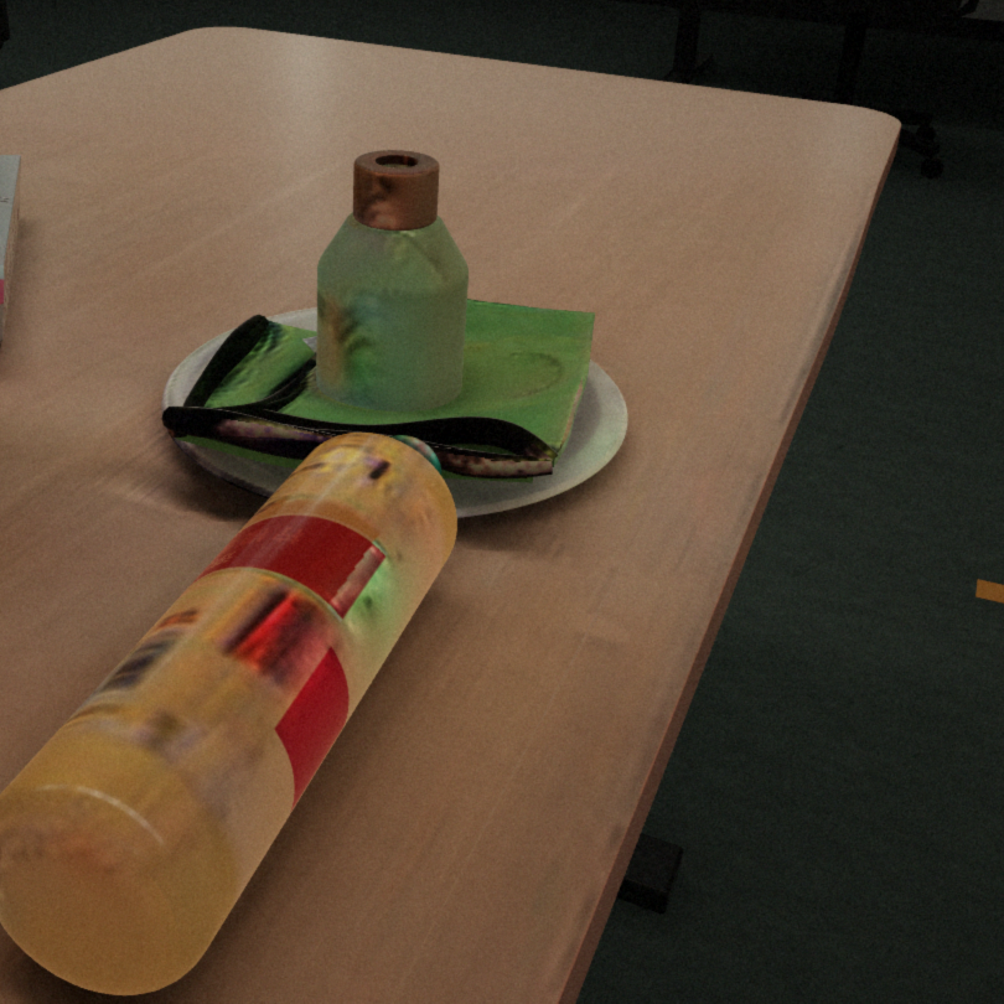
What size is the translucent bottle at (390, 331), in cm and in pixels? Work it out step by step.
Physical size ≈ 7.6 cm
Opposite edges: (387, 411), (394, 230)
Apparent size = √((394 − 387)² + (411 − 230)²) = 181 px
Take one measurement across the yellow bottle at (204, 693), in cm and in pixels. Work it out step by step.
Physical size ≈ 5.9 cm
Opposite edges: (132, 649), (319, 764)
Apparent size = √((319 − 132)² + (764 − 649)²) = 220 px
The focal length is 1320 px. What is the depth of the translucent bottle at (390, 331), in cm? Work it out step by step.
Depth = focal length × physical size / apparent size = 1320 × 7.6 / 181 = 55.4 cm
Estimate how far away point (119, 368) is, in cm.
63.5
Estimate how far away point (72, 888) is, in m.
0.297
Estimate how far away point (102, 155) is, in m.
0.952
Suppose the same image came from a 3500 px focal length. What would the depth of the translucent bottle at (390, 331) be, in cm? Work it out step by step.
Depth = focal length × physical size / apparent size = 3500 × 7.6 / 181 = 147.0 cm
